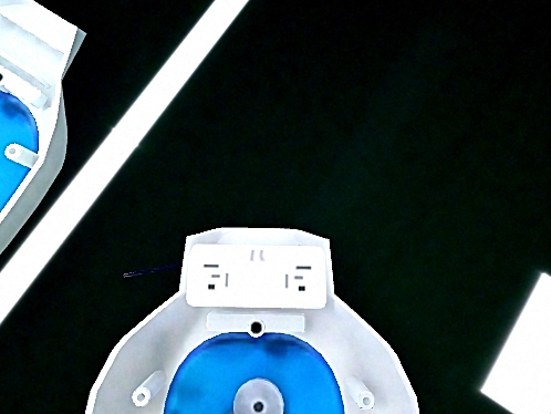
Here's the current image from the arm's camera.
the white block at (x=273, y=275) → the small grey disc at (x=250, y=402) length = 1.7 in
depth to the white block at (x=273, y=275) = 3.6 in
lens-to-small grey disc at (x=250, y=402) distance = 3.8 in
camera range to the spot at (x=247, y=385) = 3.8 in
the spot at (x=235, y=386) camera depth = 3.9 in
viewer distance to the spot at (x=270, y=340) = 4.0 in
